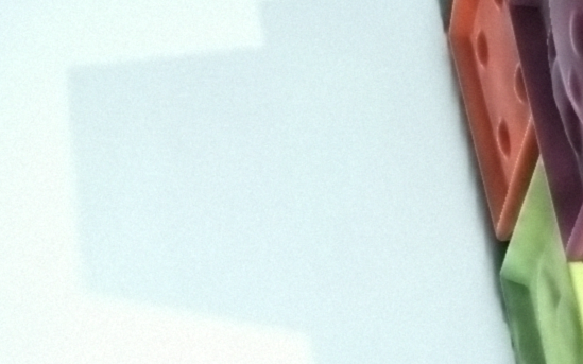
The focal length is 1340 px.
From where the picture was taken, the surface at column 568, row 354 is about 237 millimetres away.
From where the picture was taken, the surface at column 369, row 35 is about 306 millimetres away.
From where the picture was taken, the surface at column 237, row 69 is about 303 millimetres away.
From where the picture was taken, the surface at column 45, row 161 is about 293 millimetres away.
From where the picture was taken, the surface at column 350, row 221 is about 284 millimetres away.
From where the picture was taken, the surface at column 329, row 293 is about 277 millimetres away.
